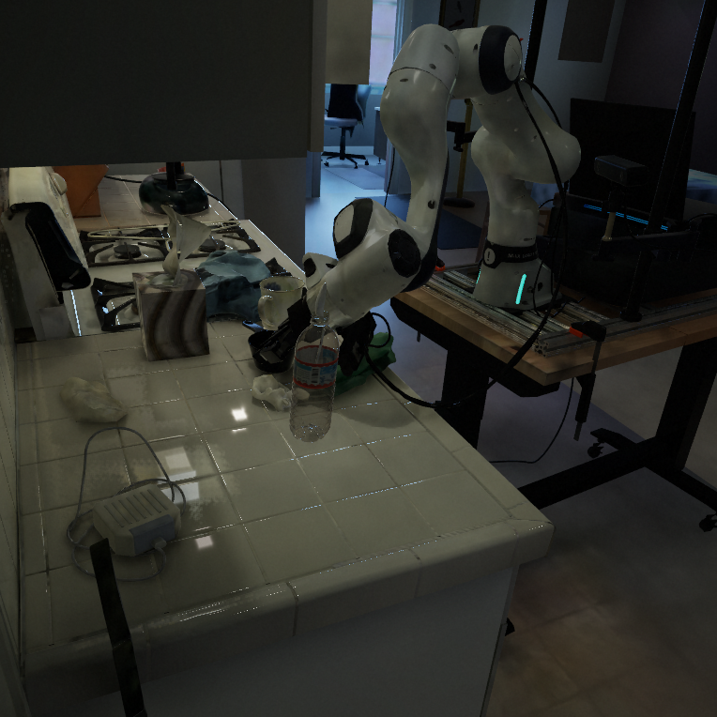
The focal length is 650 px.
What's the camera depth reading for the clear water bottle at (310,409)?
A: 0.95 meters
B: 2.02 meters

A

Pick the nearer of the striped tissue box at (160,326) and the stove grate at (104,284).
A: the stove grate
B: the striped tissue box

B

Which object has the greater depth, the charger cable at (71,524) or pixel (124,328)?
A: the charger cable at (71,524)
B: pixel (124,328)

B

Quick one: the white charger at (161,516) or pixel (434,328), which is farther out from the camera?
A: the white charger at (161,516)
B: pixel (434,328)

B

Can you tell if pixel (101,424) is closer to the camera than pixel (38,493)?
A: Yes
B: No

B

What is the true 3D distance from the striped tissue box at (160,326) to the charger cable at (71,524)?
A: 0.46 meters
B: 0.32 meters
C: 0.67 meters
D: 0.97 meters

A

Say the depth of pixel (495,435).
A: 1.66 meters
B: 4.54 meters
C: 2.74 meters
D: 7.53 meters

C

